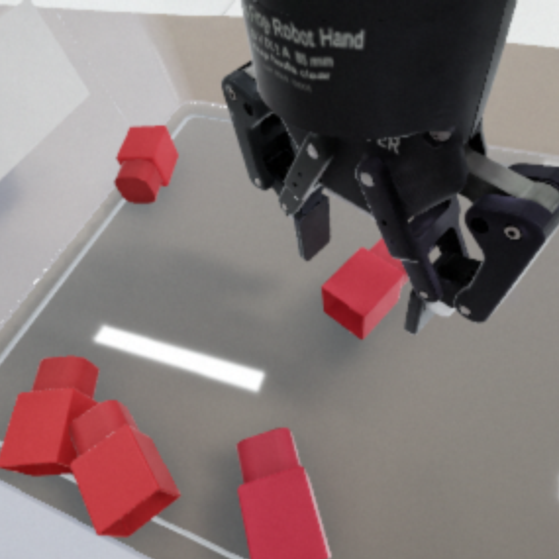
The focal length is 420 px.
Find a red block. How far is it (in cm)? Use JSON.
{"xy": [365, 306], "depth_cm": 23.4}
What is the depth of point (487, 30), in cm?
9.9
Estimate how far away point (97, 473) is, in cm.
20.1
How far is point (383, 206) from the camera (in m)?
0.150
